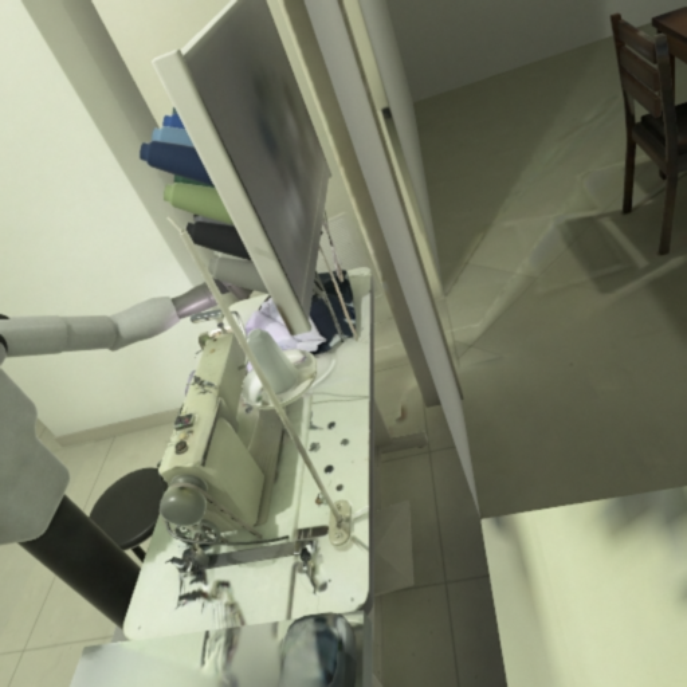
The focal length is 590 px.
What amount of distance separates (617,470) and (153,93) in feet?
6.947

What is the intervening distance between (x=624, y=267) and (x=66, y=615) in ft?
9.021

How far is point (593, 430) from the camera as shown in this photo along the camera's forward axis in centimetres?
209.6

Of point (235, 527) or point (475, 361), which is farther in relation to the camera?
point (475, 361)

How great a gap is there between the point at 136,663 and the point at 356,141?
1100mm

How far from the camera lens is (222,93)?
0.925 m

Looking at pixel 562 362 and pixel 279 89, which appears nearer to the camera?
pixel 279 89

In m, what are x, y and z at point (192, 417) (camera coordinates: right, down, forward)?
(-0.311, 0.153, 1.221)

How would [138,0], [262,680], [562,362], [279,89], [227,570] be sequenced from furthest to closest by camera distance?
1. [562,362]
2. [138,0]
3. [279,89]
4. [227,570]
5. [262,680]

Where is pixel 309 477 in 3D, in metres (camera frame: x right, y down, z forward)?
(-0.076, 0.295, 1.310)

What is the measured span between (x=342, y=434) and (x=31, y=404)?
66.1 centimetres

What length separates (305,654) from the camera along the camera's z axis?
920mm

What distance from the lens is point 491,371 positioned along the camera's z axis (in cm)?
248.5

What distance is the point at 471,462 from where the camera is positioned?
216.8cm

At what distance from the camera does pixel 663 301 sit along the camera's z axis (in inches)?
96.72

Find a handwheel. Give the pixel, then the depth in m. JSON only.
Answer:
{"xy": [192, 507], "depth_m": 1.101}

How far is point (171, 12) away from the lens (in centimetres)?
208.4

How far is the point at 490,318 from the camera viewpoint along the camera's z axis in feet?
8.999
